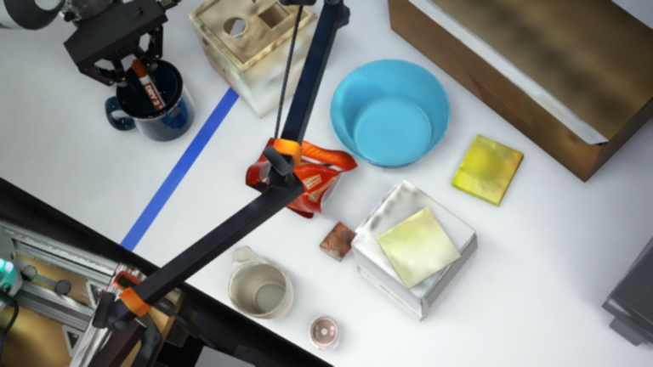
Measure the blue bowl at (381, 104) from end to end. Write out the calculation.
True span ≈ 17.7 cm
Endpoints: (337, 86), (442, 138)
Apparent span = √((442 − 337)² + (138 − 86)²) = 117 px
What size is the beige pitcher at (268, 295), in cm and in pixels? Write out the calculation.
True span ≈ 9.9 cm
Endpoints: (231, 270), (289, 309)
Apparent span = √((289 − 231)² + (309 − 270)²) = 70 px
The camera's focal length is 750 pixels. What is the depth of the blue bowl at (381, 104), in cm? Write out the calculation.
Distance = focal length × true span ÷ apparent span = 750 × 17.7 ÷ 117 = 113.5 cm
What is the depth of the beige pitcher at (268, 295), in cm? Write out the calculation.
Distance = focal length × true span ÷ apparent span = 750 × 9.9 ÷ 70 = 106.1 cm
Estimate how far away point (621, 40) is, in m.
1.045
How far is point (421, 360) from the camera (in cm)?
102.9
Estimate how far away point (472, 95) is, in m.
1.181
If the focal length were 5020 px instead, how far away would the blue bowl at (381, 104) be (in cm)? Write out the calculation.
Distance = focal length × true span ÷ apparent span = 5020 × 17.7 ÷ 117 = 759.4 cm
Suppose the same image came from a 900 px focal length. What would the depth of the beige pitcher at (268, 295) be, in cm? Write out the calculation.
Distance = focal length × true span ÷ apparent span = 900 × 9.9 ÷ 70 = 127.3 cm
